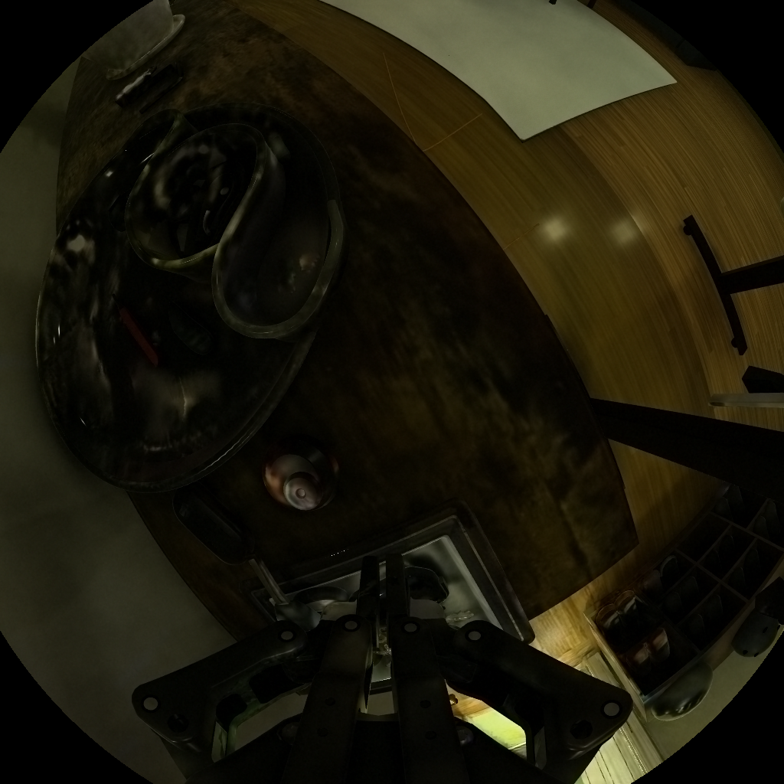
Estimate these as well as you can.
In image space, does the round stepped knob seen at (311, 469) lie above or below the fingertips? above
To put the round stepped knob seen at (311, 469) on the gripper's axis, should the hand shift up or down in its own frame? up
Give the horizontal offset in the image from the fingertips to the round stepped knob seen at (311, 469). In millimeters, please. 40 millimeters left
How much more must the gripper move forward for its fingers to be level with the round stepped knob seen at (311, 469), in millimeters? around 45 millimeters
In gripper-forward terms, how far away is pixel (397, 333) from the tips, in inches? around 2.8 inches
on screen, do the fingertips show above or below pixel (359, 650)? above
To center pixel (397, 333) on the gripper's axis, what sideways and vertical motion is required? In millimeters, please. 6 millimeters right, then 102 millimeters up
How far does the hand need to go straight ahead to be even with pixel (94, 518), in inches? around 1.1 inches
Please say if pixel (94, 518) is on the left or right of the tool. left
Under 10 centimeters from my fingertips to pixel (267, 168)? nope
